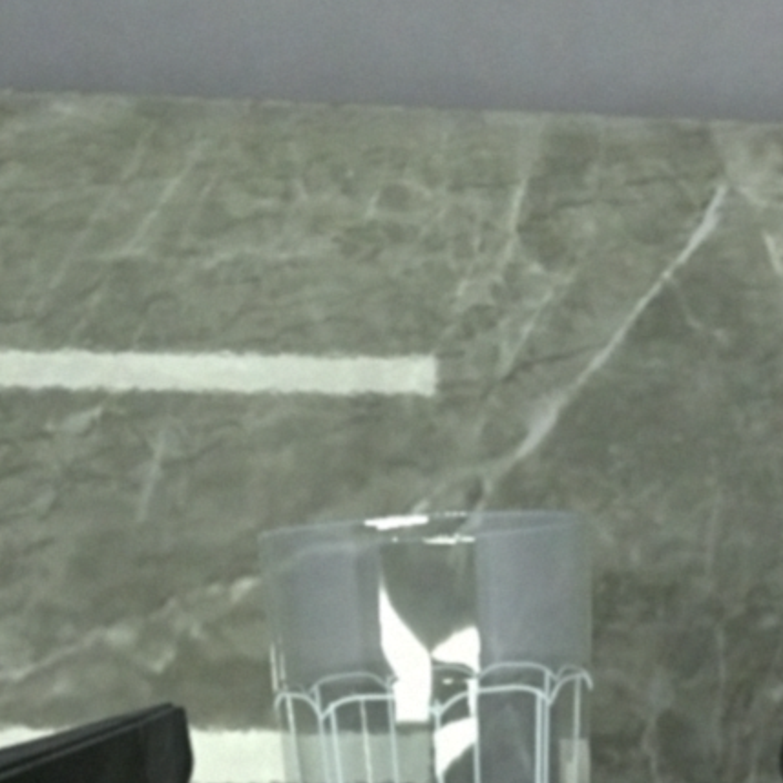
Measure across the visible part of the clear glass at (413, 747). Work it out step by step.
Physical span ≈ 6.9 cm
Opposite edges: (281, 747), (589, 747)
Apparent span = 589 − 281 = 308 px
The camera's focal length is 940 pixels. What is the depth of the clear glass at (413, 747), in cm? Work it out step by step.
Depth = focal length × physical span / apparent span = 940 × 6.9 / 308 = 21.1 cm
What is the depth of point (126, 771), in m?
0.10
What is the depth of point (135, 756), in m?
0.10
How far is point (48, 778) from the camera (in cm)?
8.2
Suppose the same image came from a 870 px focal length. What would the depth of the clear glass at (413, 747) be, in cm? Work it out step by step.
Depth = focal length × physical span / apparent span = 870 × 6.9 / 308 = 19.5 cm
